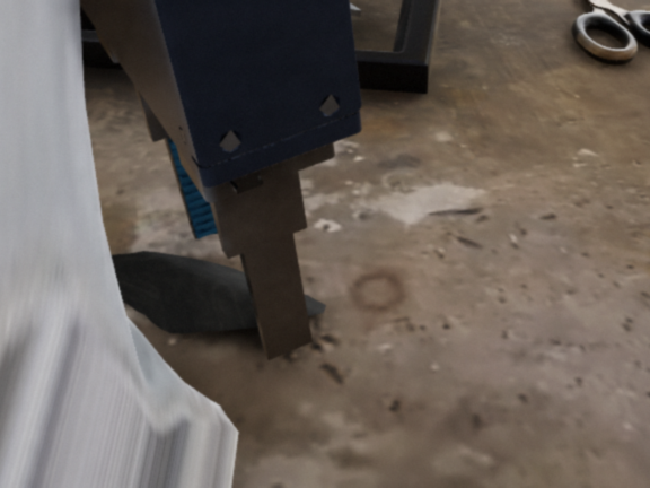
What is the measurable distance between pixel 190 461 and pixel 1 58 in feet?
0.33

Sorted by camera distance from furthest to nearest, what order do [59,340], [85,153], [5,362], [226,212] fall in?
[226,212], [85,153], [59,340], [5,362]

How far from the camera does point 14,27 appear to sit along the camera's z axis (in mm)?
143

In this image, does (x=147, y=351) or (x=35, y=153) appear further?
(x=147, y=351)

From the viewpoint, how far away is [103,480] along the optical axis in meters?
0.16

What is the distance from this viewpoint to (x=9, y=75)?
0.14m

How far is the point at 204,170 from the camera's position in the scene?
0.632 feet

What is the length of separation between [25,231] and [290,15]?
80mm

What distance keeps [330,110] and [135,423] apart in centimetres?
8.5

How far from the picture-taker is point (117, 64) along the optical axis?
1.661 ft

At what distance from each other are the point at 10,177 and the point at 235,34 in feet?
0.21

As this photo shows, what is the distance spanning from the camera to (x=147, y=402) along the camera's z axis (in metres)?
0.17

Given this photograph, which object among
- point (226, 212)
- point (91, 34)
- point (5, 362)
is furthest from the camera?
point (91, 34)

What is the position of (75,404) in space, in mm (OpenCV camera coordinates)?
(-45, 29, 150)

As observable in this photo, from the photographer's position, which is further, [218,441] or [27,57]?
[218,441]

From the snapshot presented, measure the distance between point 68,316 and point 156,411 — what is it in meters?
0.04

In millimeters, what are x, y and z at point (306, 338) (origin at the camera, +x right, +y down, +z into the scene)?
(-7, 33, 289)

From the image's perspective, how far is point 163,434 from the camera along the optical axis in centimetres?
17.7

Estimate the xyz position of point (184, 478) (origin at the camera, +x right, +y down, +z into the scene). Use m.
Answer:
(-0.032, 0.054, 0.191)

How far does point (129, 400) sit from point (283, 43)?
0.274 ft

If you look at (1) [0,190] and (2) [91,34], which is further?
(2) [91,34]

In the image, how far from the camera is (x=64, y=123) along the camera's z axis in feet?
0.51

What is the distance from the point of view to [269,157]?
0.649ft
